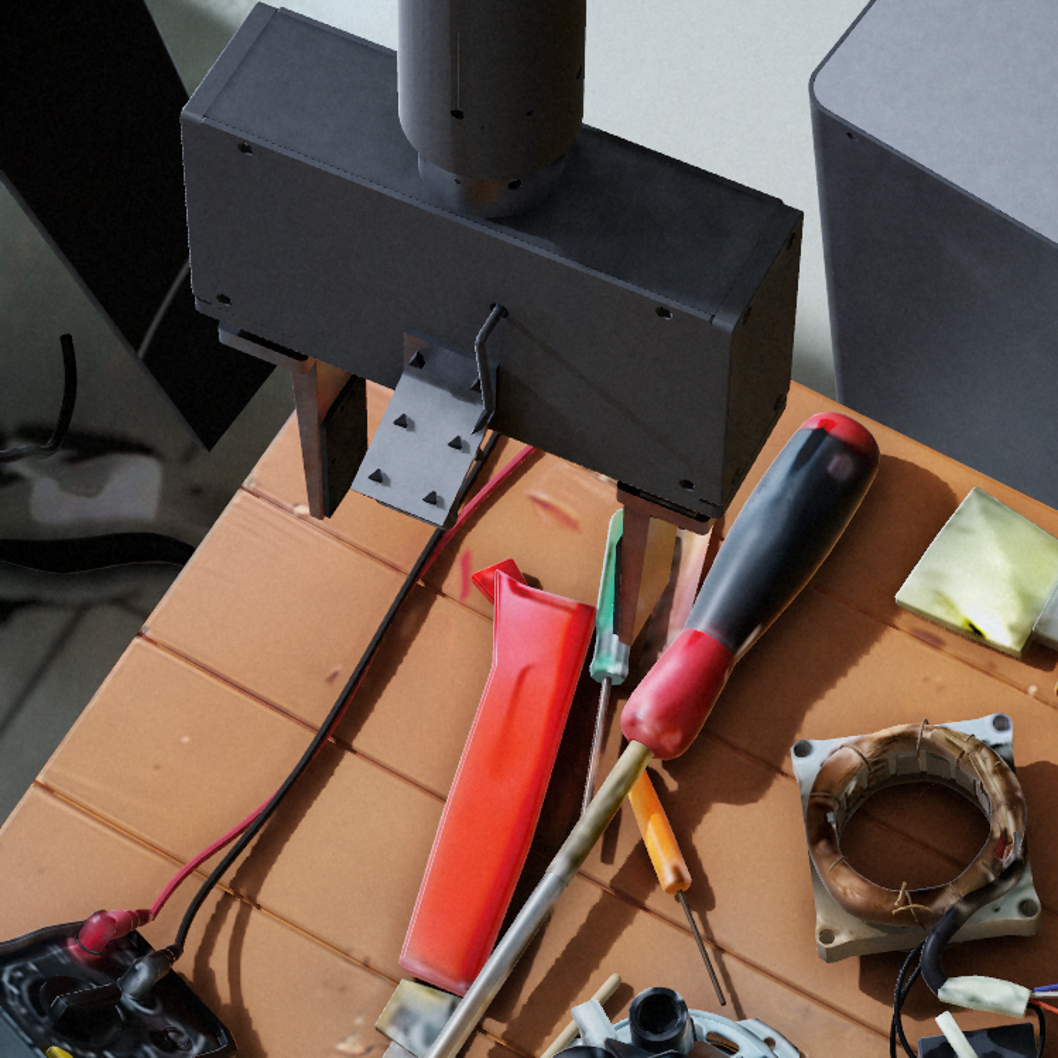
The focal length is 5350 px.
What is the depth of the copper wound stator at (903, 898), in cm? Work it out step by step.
Real size ≈ 6.3 cm
Endpoints: (816, 910), (1032, 881)
Size in pixels = √((1032 - 816)² + (910 - 881)²) = 218 px
Distance = focal length × real size / size in pixels = 5350 × 6.3 / 218 = 154.6 cm
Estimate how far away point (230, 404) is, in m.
2.060
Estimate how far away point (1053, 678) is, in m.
1.612
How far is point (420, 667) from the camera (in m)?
1.625
